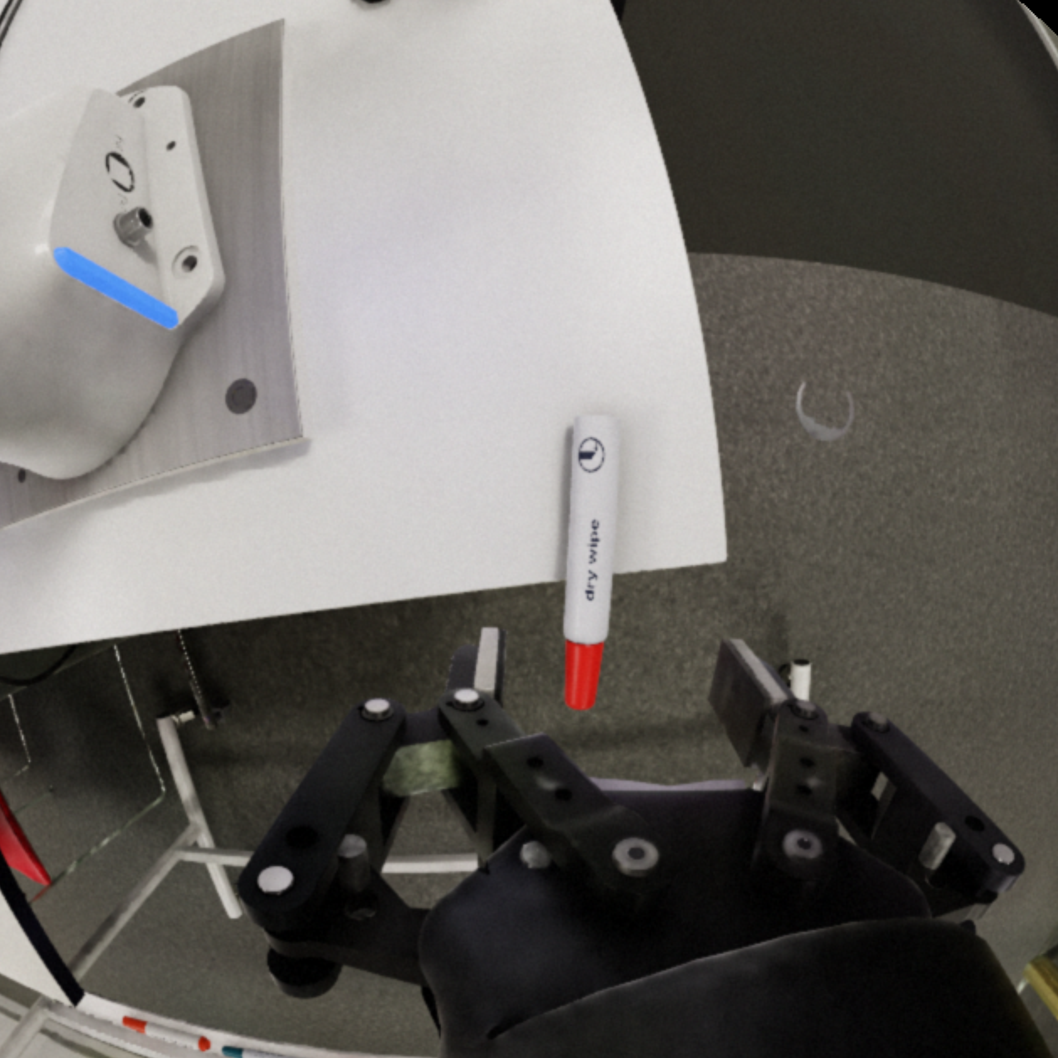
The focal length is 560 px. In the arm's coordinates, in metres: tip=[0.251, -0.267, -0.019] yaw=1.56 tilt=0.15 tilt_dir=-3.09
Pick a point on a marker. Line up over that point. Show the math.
Marker: at (596, 461)
Going straight down, the gripper lands at: (591, 615)
Error right in the image ~ -0.003 m
Error up in the image ~ 0.060 m
Image right, in the arm's axes = (cos(yaw), sin(yaw)) = (cos(1.56), sin(1.56)) = (0.011, 1.000)
Image up, in the arm's axes = (-sin(yaw), cos(yaw)) = (-1.000, 0.011)
Move = error right * image right + error up * image up = -0.003 * (0.011, 1.000) + 0.060 * (-1.000, 0.011) = (-0.060, -0.002) m
Target = tip + move = (0.251, -0.267) + (-0.060, -0.002) = (0.191, -0.269) m
Distance to move = sqrt((-0.060)**2 + (-0.002)**2) = 0.060 m
Lined up already (within 0.02 m)? 0.060 >= 0.02, so no
